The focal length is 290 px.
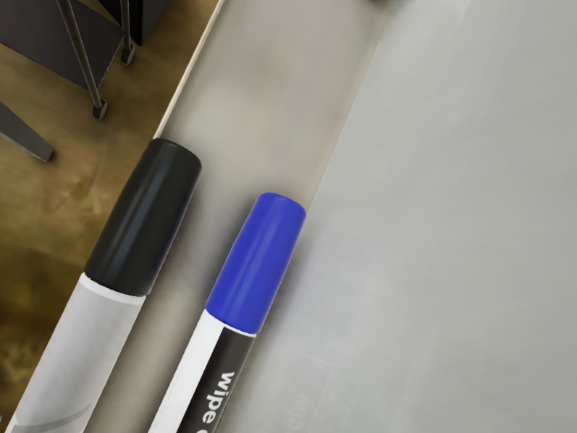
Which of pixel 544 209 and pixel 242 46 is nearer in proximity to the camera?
pixel 544 209

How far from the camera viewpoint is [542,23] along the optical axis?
70mm

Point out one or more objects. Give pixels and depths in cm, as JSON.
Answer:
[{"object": "trolley", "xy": [11, 17], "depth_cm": 53.7}]

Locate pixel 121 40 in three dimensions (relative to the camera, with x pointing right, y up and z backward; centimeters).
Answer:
(-41.7, 41.9, -65.1)

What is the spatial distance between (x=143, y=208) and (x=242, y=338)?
4.3 cm

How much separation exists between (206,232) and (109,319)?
38 mm

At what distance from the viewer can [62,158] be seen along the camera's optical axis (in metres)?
0.675

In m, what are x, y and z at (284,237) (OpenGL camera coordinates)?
(-0.004, -0.007, -0.083)

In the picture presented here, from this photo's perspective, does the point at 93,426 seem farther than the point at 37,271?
No

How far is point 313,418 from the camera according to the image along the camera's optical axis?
0.064m

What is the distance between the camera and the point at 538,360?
0.144 ft

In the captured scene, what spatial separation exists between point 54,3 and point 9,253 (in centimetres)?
60.6

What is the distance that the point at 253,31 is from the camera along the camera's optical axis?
9.9cm

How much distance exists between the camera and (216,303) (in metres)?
0.077

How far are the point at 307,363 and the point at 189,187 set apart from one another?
0.054m

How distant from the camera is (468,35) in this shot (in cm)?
8.6

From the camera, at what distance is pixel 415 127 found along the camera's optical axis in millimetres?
84

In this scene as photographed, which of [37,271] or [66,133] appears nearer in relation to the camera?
[37,271]
